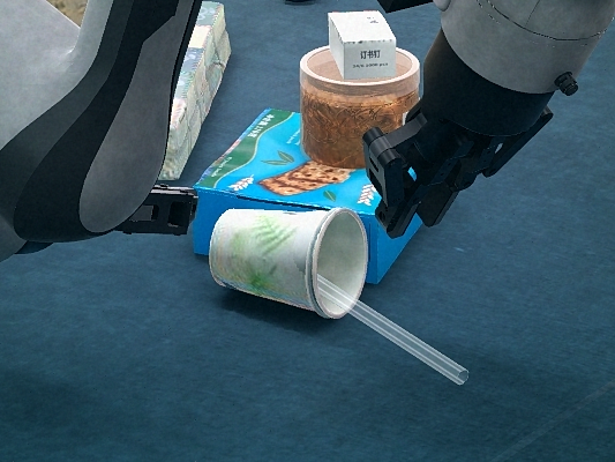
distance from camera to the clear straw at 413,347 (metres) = 1.43
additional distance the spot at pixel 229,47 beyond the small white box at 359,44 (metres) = 0.36
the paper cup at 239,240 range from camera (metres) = 1.49
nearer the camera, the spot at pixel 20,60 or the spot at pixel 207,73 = spot at pixel 20,60
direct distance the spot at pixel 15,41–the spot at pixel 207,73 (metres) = 0.70
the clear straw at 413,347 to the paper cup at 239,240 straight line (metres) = 0.14
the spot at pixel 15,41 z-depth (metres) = 1.12
